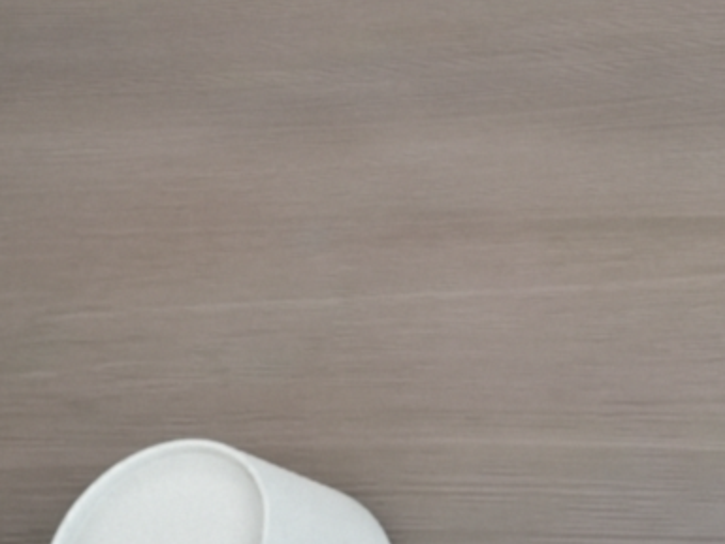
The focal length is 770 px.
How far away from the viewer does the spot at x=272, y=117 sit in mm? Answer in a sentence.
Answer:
The distance from the camera to the spot at x=272, y=117 comes out to 369 mm.
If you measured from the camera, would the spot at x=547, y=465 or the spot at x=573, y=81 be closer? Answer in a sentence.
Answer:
Of the spot at x=547, y=465 and the spot at x=573, y=81, the one in front from the camera's view is the spot at x=547, y=465.
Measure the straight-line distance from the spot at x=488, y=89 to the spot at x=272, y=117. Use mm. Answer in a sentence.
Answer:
As the crow flies, the spot at x=488, y=89 to the spot at x=272, y=117 is 97 mm.
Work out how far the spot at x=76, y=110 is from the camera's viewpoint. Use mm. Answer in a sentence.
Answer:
The estimated depth of the spot at x=76, y=110 from the camera is 399 mm.
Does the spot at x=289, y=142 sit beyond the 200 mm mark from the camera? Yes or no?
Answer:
yes
